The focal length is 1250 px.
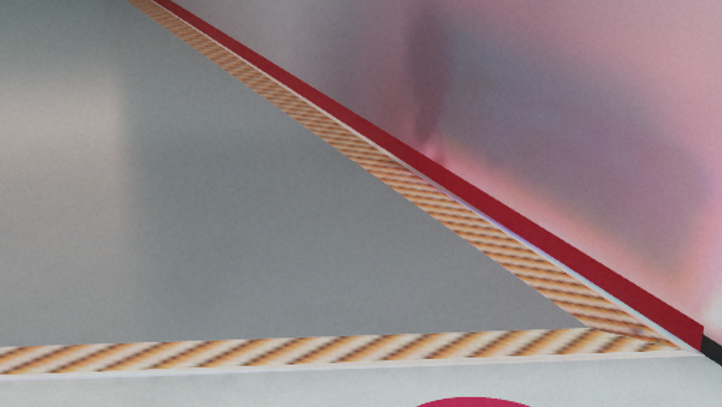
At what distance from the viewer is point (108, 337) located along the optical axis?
172.3 centimetres

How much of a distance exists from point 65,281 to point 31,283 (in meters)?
0.049

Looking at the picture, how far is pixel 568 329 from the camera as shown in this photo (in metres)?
1.805

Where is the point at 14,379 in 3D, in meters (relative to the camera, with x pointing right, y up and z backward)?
(-0.436, -0.222, -1.588)

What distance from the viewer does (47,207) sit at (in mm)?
2253

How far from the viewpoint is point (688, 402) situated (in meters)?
1.594

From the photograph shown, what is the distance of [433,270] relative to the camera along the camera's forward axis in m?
2.019

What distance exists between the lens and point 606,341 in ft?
5.808

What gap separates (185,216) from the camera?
2.231m

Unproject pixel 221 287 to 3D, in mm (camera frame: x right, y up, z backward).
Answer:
(-213, -128, -1913)

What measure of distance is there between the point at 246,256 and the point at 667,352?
0.700 metres

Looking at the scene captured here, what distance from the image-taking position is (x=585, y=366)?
66.40 inches

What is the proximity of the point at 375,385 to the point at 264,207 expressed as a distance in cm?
75.5

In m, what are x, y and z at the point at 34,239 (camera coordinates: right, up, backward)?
(-0.540, -0.060, -2.087)

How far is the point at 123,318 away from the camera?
1.785 metres

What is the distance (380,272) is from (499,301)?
0.211 meters
